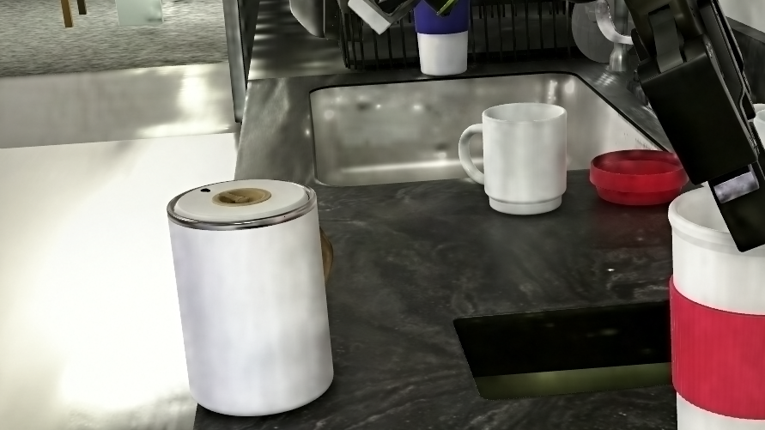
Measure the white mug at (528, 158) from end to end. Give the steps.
Physical size: about 10.7 cm
Endpoints: (459, 158), (566, 158)
Size in pixels = 566 - 459 = 107 px
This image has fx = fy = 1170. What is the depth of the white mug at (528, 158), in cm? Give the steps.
Distance from the camera = focal length * physical size / size in pixels = 1170 * 10.7 / 107 = 117.0 cm
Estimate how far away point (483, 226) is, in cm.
107.0
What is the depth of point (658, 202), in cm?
110.5
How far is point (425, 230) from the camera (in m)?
1.07
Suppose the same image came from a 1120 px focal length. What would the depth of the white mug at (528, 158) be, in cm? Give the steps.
Distance from the camera = focal length * physical size / size in pixels = 1120 * 10.7 / 107 = 112.0 cm
